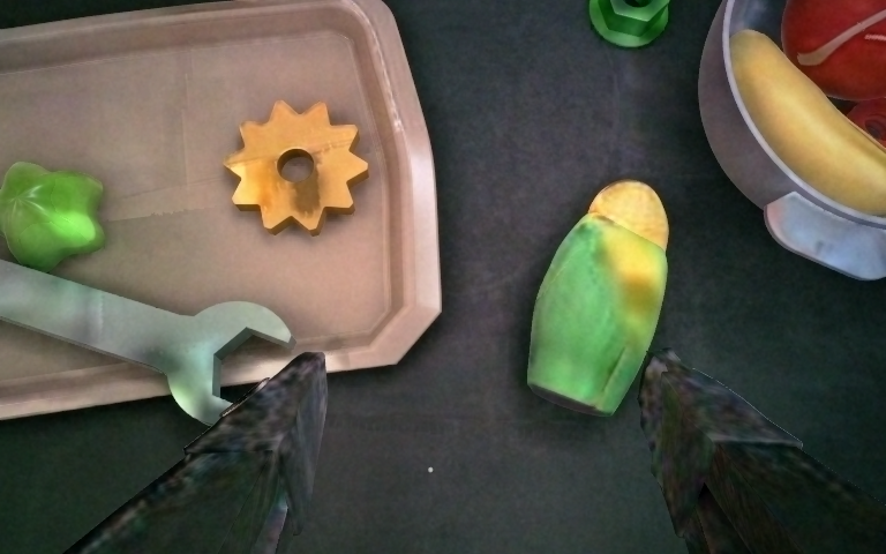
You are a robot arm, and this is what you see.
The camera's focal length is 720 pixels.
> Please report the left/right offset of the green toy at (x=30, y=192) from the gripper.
Left 14.6 cm.
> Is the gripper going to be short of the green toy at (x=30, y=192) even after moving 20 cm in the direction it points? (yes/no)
No.
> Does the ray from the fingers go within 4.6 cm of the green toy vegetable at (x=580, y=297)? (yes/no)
No.
